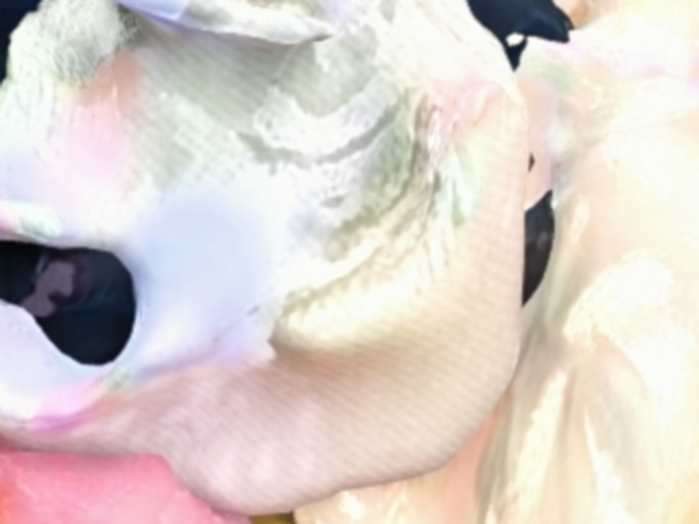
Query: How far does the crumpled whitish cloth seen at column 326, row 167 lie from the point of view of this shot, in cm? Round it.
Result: 90 centimetres.
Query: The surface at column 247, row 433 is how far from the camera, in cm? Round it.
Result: 91 centimetres.
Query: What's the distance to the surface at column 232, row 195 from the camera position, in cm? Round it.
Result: 89 centimetres.
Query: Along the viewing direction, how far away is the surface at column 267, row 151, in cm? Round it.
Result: 89 centimetres.
